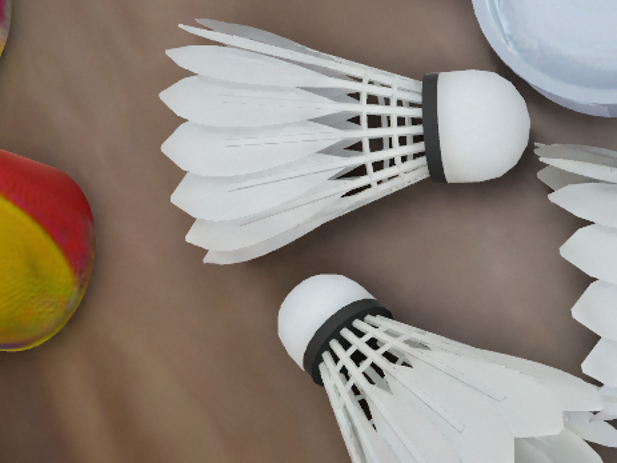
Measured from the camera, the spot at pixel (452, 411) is 173 millimetres away.
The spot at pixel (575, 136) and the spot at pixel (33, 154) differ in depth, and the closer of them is the spot at pixel (575, 136).
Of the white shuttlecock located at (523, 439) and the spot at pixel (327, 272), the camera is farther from the spot at pixel (327, 272).
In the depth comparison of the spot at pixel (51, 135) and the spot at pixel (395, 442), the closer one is the spot at pixel (395, 442).
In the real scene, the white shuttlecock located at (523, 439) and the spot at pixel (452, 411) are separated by 41 millimetres, point to point.
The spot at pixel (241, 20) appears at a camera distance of 265 millimetres.
